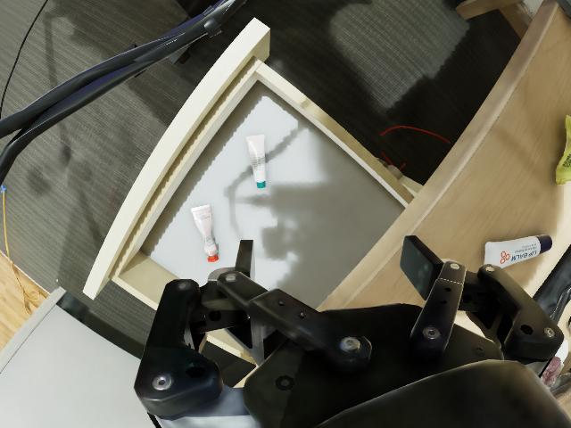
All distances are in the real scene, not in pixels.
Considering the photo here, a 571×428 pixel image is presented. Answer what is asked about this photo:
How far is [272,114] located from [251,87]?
4.5 cm

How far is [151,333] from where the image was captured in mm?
78

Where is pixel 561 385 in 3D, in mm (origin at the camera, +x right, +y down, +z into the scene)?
(503, 313, 285)

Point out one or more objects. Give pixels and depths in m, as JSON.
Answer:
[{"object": "small tube", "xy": [516, 248], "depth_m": 0.186}]

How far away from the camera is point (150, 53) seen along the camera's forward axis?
7.2cm

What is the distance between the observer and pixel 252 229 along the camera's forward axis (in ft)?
1.34

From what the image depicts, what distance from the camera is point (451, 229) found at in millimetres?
190

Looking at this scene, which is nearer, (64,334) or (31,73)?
(31,73)

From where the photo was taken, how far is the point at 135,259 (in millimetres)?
388

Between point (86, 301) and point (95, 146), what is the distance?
2.376ft

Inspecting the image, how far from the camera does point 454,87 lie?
0.86 meters

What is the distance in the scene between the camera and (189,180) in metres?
0.38

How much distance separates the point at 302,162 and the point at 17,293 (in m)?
1.71

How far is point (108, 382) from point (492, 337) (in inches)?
50.10

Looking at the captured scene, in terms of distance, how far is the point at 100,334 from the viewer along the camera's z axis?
3.346 feet

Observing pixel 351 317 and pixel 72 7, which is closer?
pixel 351 317

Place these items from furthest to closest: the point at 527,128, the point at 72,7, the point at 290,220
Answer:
the point at 72,7 > the point at 290,220 > the point at 527,128

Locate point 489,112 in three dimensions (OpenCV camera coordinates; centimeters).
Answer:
(15.2, -7.5, 16.9)
